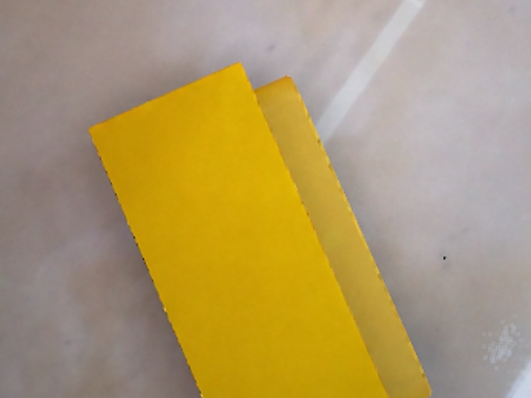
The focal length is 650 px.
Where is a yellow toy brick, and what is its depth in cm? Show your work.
Position in the image: (240, 268)
Edges: (170, 324), (365, 238)
Apparent size = √((365 - 170)² + (324 - 238)²) = 213 px
Real size ≈ 2.4 cm
Depth = focal length × real size / apparent size = 650 × 2.4 / 213 = 7.3 cm
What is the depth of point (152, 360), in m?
0.105
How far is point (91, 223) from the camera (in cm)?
10.7
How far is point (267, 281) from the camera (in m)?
0.074
